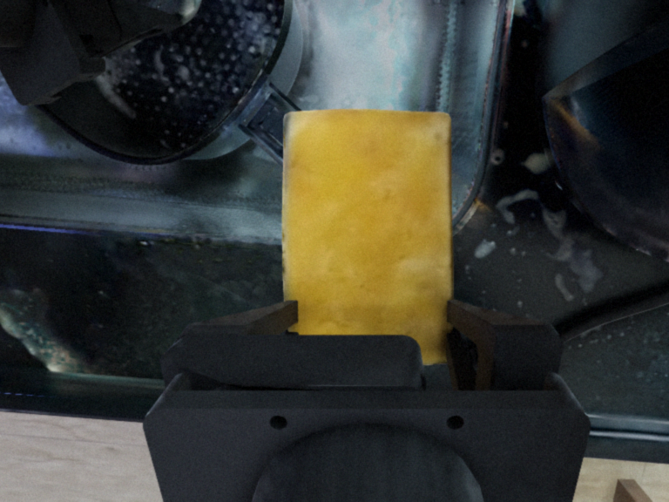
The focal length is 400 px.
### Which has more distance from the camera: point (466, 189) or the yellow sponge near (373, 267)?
point (466, 189)

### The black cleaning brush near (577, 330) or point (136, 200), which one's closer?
the black cleaning brush near (577, 330)

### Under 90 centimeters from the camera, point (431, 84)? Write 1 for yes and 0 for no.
1

